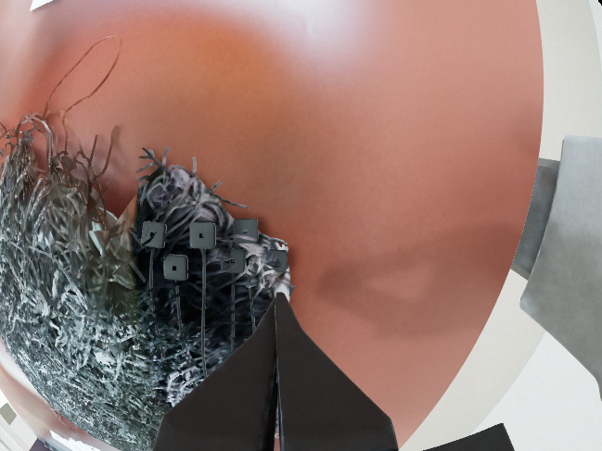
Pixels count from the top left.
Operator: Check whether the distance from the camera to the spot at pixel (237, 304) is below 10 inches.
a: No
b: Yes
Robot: b
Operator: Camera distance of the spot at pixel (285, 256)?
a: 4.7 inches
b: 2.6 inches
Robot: a
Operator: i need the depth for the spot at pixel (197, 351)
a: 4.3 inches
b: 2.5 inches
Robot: a
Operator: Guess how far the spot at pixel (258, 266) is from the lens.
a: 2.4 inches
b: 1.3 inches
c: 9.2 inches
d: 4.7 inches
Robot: d
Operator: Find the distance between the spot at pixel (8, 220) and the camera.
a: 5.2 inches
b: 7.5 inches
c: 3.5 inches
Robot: c
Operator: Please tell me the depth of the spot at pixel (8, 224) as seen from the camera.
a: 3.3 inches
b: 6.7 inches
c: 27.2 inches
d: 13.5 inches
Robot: a
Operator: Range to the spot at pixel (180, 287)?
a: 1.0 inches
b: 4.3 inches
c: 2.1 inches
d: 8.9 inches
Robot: b
